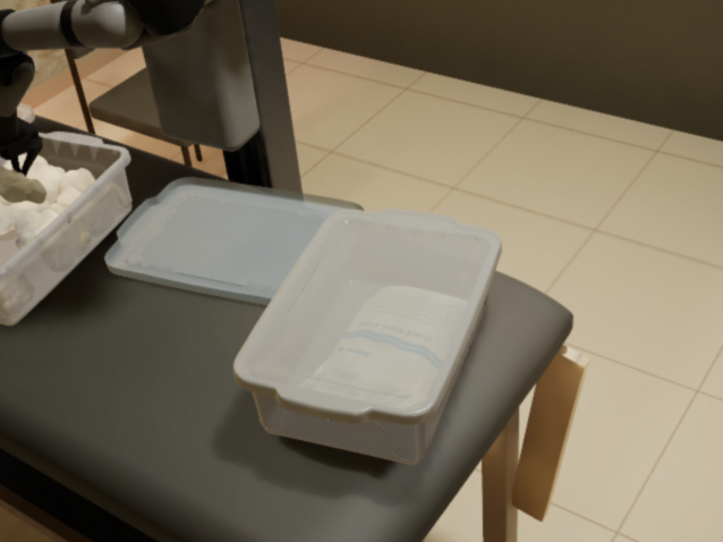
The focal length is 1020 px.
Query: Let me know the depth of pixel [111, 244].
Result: Approx. 177cm.
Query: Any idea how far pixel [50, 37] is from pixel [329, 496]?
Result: Approx. 70cm.
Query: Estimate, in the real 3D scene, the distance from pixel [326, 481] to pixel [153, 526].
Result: Approx. 24cm.
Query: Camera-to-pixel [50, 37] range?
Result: Approx. 135cm.
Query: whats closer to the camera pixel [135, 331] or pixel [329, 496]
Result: Pixel [329, 496].
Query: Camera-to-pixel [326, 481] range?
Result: Approx. 132cm.
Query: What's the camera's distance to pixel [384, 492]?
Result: Approx. 131cm.
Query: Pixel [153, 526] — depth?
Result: Approx. 134cm.
